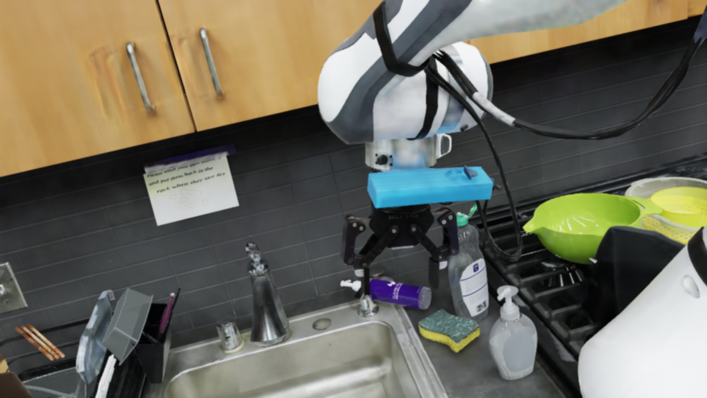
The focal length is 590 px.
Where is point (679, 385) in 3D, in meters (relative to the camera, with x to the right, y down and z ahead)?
(0.205, 0.117, 0.371)

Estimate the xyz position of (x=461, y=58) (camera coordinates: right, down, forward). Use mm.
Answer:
(107, -139, 583)

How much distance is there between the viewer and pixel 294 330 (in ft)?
4.18

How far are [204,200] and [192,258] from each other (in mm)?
139

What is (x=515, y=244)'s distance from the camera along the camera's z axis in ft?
4.30

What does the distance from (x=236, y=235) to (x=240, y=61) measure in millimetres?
505

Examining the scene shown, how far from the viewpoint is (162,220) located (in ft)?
4.14

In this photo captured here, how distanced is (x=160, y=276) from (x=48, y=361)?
32.4 cm

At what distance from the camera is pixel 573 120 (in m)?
1.36

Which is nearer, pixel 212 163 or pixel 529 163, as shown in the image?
pixel 212 163

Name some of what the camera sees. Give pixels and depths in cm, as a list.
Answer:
- translucent container (88, 359): 107.0 cm
- clear grey box (121, 334): 105.9 cm
- green colander bowl (568, 227): 118.4 cm
- stove grate (577, 335): 93.2 cm
- clear soap pump bottle (512, 364): 99.1 cm

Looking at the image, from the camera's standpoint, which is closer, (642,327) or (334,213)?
(642,327)

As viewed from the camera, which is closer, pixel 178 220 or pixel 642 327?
pixel 642 327

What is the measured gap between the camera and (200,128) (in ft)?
3.03

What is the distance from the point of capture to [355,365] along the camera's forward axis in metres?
1.27

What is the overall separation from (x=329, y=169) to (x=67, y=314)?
2.164 feet

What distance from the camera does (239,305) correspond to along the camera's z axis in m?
1.36

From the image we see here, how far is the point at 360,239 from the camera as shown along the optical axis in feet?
4.47
